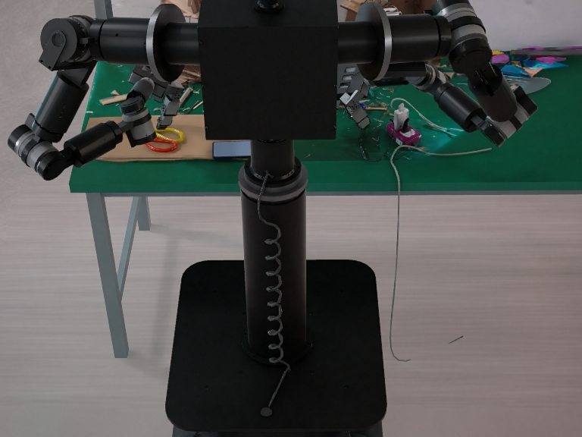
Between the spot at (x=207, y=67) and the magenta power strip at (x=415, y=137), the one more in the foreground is the spot at (x=207, y=67).
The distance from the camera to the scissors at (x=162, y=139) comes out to 9.5 feet.
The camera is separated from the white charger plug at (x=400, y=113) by 9.4 feet.
